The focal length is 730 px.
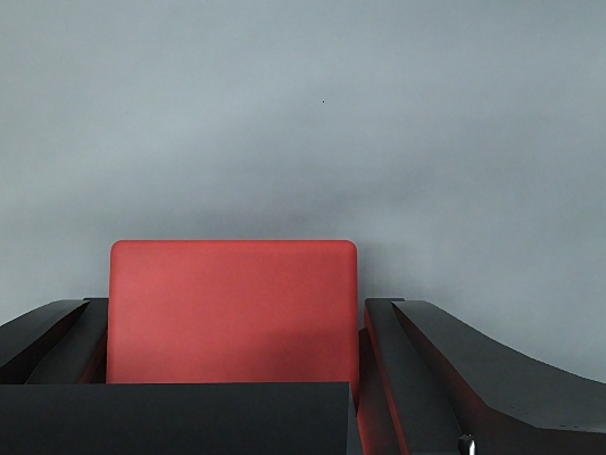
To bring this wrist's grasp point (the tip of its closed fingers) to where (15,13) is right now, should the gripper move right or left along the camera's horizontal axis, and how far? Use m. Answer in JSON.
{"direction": "left", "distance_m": 0.050}

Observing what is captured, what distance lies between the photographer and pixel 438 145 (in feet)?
0.486

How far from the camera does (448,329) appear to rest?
0.340ft

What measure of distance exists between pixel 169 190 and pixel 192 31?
3.4 cm

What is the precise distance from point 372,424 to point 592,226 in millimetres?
75

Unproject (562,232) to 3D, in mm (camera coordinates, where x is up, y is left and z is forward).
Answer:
(-1, -51, 146)

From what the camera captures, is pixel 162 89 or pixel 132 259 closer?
pixel 132 259

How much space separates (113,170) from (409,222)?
6.0 cm

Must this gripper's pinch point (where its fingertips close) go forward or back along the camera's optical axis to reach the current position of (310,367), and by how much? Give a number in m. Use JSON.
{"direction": "back", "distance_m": 0.025}

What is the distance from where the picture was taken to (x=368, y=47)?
0.151 m

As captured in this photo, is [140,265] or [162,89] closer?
[140,265]

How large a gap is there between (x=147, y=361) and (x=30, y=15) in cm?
8.7

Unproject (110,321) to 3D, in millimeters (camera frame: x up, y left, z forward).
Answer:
(-13, 27, 103)

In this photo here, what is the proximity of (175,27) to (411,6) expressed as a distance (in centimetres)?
4.9

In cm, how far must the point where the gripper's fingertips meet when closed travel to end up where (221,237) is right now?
2.7

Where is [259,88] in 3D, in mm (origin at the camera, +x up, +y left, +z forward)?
(28, 9, 149)

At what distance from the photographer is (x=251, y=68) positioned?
15.0 cm

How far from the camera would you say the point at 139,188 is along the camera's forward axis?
0.480ft

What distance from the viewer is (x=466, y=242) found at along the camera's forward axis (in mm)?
146

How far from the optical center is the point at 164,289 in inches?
4.08

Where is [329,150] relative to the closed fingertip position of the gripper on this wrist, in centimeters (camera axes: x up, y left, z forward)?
(3.7, -1.5, 2.0)

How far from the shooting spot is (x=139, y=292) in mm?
103

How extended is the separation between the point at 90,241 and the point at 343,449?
12.4 cm

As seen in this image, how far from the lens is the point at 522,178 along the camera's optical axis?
0.484 feet

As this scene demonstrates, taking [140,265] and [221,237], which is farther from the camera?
[221,237]
